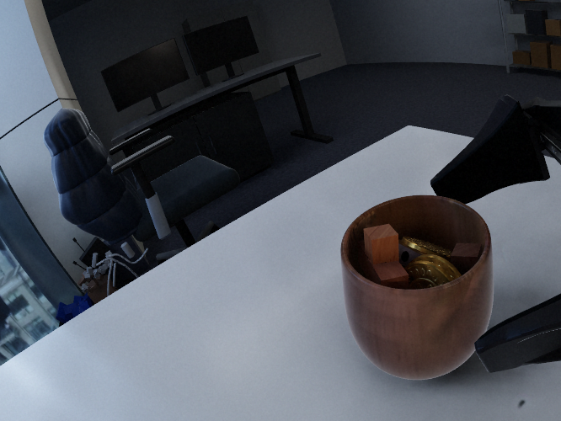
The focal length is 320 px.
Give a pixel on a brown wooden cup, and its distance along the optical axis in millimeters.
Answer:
(444, 337), 108 millimeters

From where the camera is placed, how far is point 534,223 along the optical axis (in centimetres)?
20.1

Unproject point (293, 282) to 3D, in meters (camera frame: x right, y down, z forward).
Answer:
(0.010, 0.056, 0.246)

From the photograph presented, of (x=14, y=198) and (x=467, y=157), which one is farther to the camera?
(x=14, y=198)

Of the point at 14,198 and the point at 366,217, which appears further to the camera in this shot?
the point at 14,198

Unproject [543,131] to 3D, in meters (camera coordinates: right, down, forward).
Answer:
(0.147, -0.046, 0.134)

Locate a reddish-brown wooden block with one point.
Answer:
(382, 242)

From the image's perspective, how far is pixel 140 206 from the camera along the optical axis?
4.030 feet

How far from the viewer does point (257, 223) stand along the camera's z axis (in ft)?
1.117

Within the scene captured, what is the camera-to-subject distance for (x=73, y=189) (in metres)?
0.972

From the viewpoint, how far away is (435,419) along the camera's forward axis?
12.2 cm

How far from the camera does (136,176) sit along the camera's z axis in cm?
104.3

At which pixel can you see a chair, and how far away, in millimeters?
(200,178), 1323 millimeters

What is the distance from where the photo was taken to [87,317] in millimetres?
292

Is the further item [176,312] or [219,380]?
[176,312]

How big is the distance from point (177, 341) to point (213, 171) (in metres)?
1.163

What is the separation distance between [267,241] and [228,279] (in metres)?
0.056

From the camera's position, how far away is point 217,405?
17.0 cm

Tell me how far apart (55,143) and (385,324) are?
115.3 cm

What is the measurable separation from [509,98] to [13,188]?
2.000 meters
